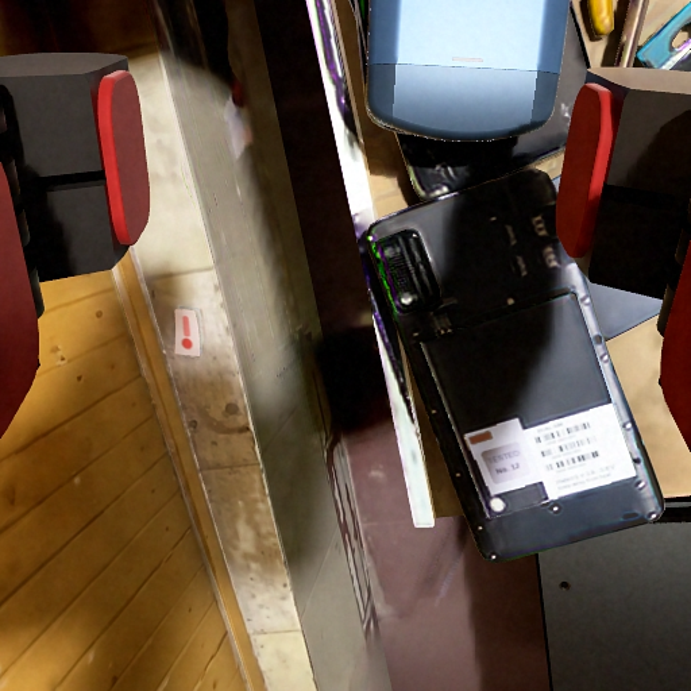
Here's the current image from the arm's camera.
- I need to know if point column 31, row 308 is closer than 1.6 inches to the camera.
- no
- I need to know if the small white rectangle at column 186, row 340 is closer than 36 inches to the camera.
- yes
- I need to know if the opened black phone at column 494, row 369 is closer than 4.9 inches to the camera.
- no
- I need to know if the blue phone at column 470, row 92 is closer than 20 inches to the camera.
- yes
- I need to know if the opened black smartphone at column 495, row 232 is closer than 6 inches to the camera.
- no
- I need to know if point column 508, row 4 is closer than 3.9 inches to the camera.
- no
